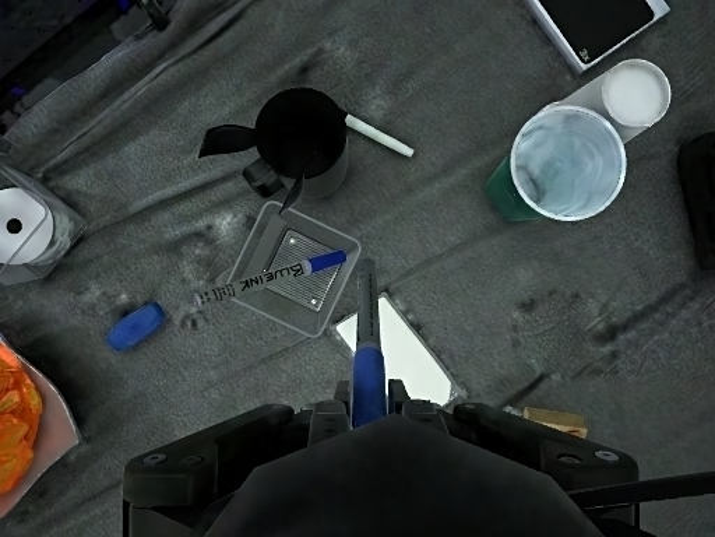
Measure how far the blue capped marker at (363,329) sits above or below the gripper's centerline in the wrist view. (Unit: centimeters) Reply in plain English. Shift 3.1 cm up to line up.
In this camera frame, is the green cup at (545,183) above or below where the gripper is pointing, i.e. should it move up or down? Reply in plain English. Camera frame says up.
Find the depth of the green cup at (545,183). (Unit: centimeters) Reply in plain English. It's roughly 45.1 cm from the lens.
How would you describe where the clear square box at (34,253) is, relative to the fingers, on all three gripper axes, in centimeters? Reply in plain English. To get to the clear square box at (34,253): 32.7 cm left, 8.4 cm up and 20.4 cm forward.
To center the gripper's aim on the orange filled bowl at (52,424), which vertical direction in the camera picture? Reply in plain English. Move down in the image.
